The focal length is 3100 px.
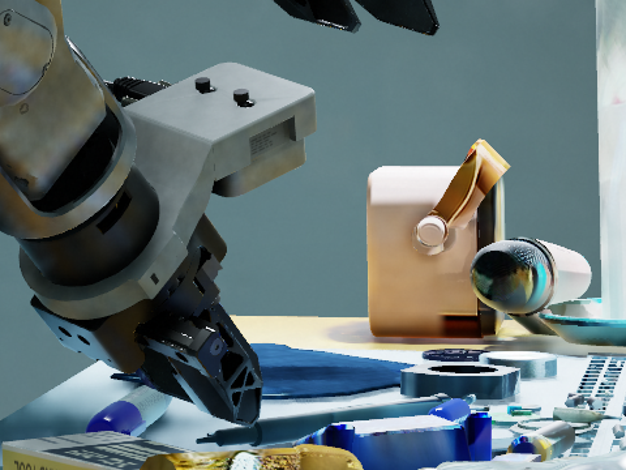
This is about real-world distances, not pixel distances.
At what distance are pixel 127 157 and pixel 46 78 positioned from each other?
5.0cm

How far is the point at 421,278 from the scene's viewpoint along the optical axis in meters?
1.546

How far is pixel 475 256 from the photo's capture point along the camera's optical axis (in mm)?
1495

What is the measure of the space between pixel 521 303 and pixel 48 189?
487 millimetres

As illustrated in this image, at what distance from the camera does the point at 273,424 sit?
1182 millimetres

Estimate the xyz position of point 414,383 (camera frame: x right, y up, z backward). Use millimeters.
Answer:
(43, -63, -1325)

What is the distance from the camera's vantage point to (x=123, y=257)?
1072 millimetres

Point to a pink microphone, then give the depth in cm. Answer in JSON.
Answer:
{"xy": [528, 286], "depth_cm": 148.7}

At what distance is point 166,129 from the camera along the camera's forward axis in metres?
1.100

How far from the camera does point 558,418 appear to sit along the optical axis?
1.223 meters

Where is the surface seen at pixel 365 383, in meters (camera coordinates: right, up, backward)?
(0.023, -0.064, -1.349)

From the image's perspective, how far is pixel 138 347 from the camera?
43.13 inches

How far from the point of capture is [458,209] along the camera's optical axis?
60.54 inches

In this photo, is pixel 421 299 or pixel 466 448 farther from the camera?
pixel 421 299

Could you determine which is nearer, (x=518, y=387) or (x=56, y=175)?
(x=56, y=175)

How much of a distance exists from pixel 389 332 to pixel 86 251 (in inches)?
19.99

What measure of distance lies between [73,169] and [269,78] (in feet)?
0.309

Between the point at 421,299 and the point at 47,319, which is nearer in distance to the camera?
the point at 47,319

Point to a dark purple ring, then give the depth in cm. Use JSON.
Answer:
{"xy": [475, 354], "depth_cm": 147.2}

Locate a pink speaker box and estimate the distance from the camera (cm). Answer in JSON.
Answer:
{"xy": [427, 281], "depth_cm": 154.6}
